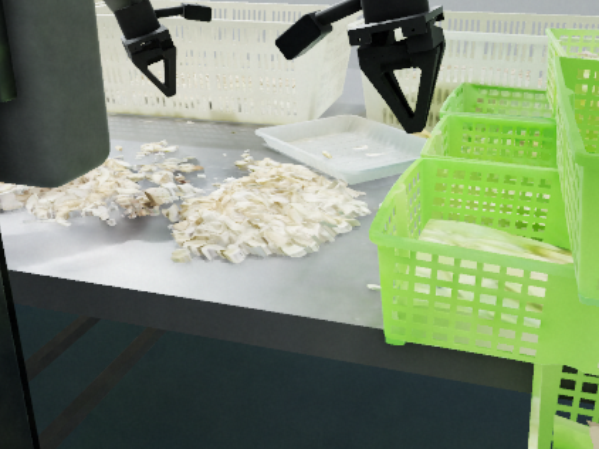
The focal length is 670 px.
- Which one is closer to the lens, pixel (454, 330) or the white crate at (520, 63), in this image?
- Pixel (454, 330)
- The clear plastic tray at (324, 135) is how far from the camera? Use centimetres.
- Approx. 115.7 cm
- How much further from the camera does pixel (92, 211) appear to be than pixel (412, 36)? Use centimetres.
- Approx. 30.1 cm
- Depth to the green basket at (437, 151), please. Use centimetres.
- Approx. 78.6 cm
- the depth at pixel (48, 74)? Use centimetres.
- Approx. 52.6 cm
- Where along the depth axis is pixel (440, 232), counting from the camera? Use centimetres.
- Approx. 64.8 cm
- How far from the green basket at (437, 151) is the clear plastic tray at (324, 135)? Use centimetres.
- Approx. 39.6 cm
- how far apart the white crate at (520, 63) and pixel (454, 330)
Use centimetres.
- Approx. 64.7 cm
